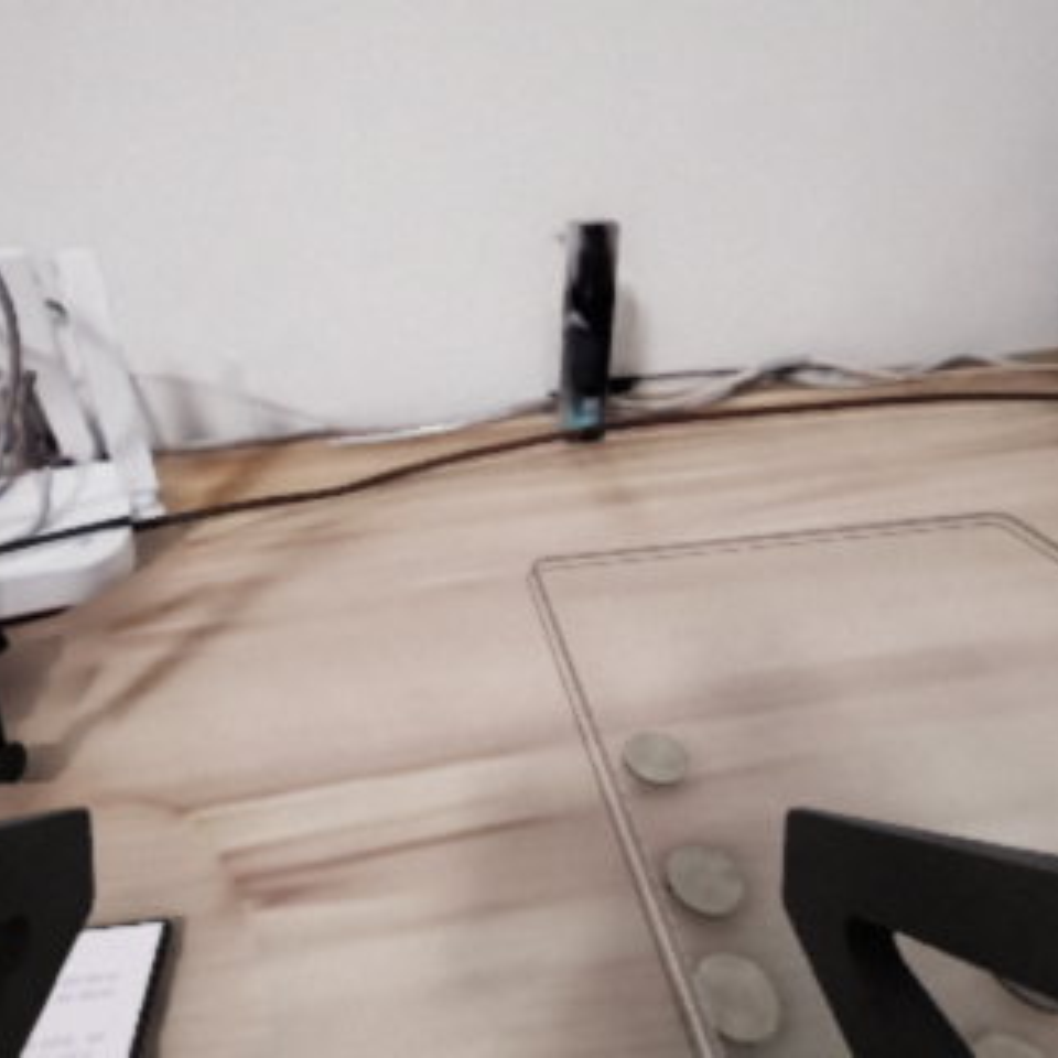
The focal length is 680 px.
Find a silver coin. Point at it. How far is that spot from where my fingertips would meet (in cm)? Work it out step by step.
Where the fingertips would meet: at (438, 855), depth ≈ 9.4 cm
Silver coin: at (659, 765), depth ≈ 26.7 cm
Ahead = object depth - fingertip depth = 26.7 - 9.4 = 17.3 cm
Right of the fingertips ≈ 8.4 cm
Down from the fingertips ≈ 4.8 cm
Straight-line distance = √(ahead² + right² + down²) = √(17.3² + 8.4² + 4.8²) = 19.8 cm
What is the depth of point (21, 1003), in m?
0.078
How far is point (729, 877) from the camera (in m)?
0.228
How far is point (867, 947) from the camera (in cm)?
7.9
